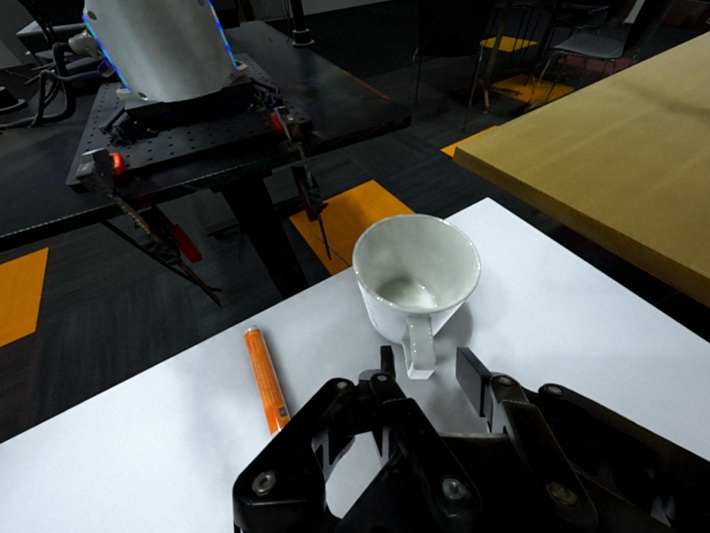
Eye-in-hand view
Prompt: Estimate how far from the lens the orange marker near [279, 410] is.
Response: Depth: 195 mm.

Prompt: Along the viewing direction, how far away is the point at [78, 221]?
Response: Close to 285 mm.

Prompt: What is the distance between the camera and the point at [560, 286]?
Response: 254 mm.

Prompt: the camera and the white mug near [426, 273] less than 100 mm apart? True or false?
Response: false

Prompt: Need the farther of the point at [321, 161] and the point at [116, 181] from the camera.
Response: The point at [321, 161] is more distant.

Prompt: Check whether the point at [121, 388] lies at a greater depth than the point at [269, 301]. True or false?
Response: false

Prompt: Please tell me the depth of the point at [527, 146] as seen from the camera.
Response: I'd say 423 mm.

